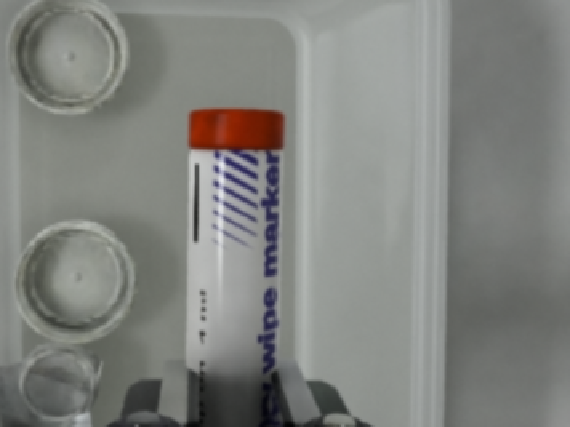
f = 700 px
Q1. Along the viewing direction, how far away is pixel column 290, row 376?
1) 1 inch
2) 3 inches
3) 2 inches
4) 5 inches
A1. 4)

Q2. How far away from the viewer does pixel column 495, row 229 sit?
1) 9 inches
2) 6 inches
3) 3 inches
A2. 1)

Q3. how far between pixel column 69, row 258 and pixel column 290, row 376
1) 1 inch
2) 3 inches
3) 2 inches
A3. 2)

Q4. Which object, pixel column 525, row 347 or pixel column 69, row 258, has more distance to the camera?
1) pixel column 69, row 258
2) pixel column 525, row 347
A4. 2)

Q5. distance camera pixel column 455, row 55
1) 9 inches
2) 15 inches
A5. 1)

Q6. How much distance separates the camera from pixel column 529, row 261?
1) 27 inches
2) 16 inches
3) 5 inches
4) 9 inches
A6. 4)

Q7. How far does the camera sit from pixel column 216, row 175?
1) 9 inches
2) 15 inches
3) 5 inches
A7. 3)

